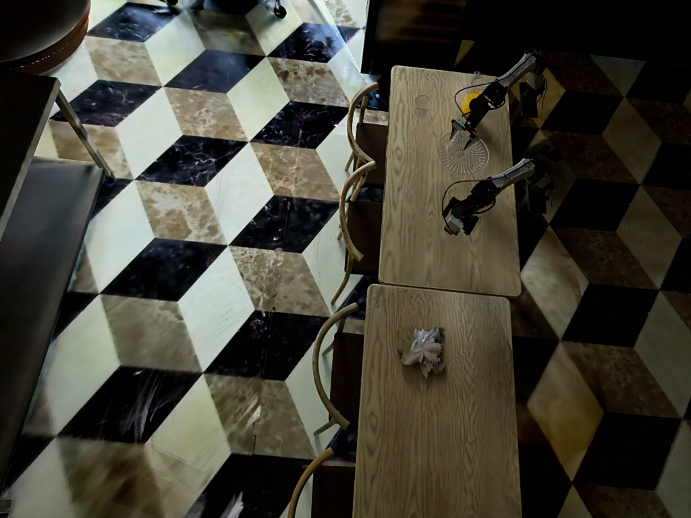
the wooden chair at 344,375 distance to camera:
2.2 metres.
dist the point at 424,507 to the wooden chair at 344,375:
0.6 metres.
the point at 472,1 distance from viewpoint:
3.0 metres.
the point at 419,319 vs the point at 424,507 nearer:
The point at 424,507.
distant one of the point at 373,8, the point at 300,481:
The point at 373,8.
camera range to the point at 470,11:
3.0 metres.
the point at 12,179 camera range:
2.1 metres.
